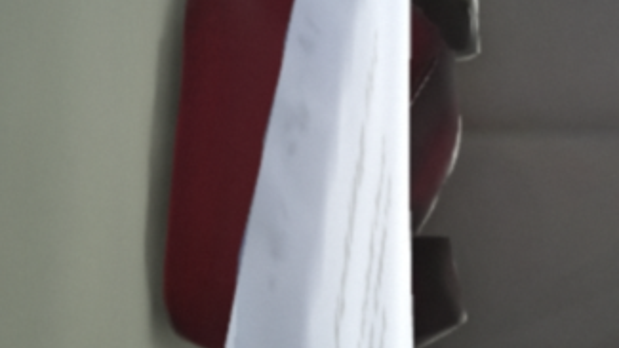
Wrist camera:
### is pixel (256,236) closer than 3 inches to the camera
no

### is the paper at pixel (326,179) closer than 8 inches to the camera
yes

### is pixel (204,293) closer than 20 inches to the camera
no

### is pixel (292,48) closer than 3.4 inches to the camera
no

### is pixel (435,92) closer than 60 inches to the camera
yes

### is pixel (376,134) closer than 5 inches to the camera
no

